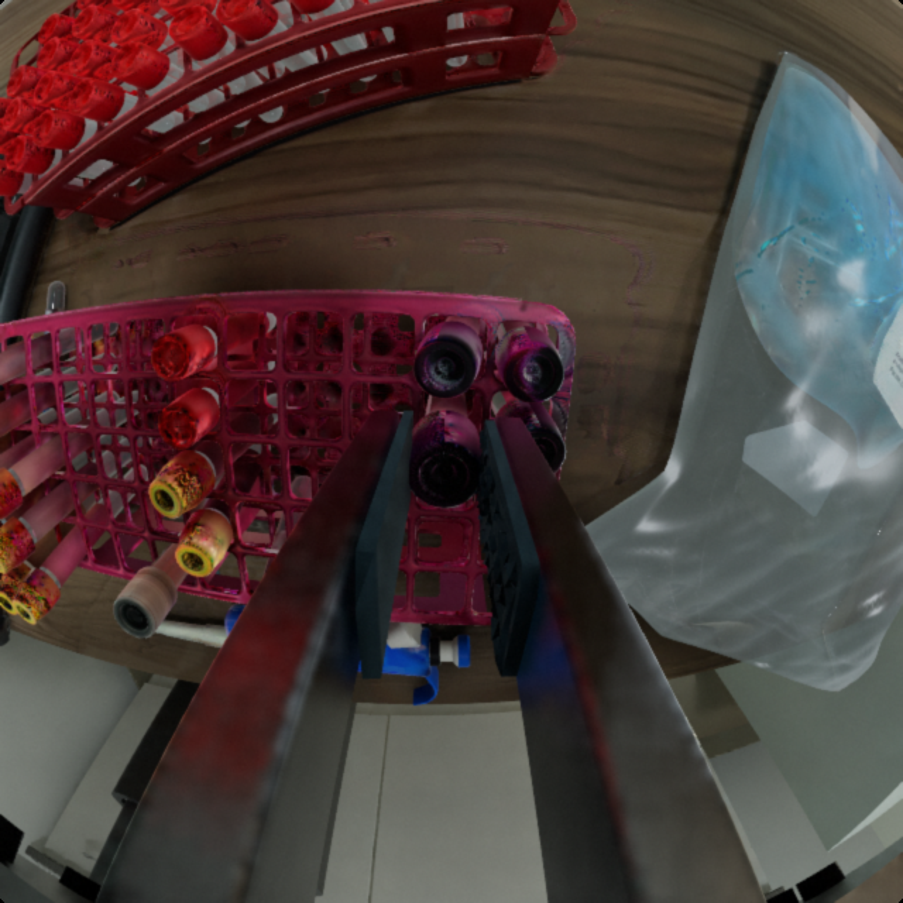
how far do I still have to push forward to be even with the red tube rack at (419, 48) 7.1 centimetres
